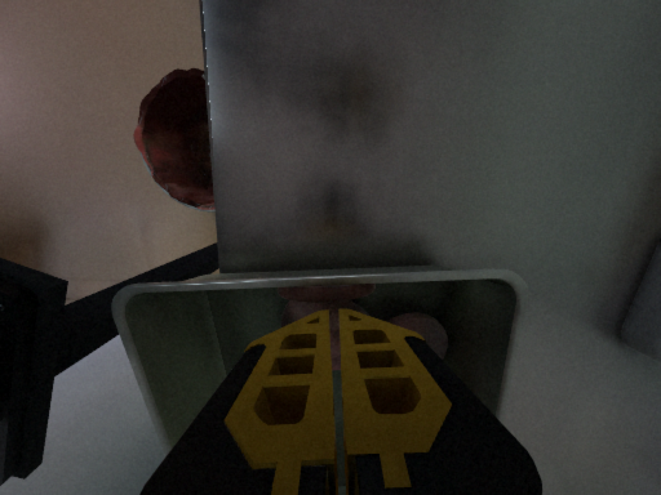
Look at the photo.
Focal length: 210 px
Query: How close are the fingertips to the sausage slice located at (351, 290), distance-wise?
a: 1.1 in
b: 0.6 in
Result: b
Query: what's the forward distance to point (256, 18) from the fingertips along the gripper's pointing direction
a: 21.0 in
b: 11.9 in
c: 3.8 in
d: 6.7 in
Result: c
Query: Give the horizontal offset in the image from the fingertips to point (389, 13).
a: 1.4 in to the right
b: 1.4 in to the left
Result: a
Query: is point (256, 18) left of the jaws
a: Yes
b: No
Result: a
Query: Where's point (398, 208) relative to the claw, left or right?
a: left
b: right
Result: b
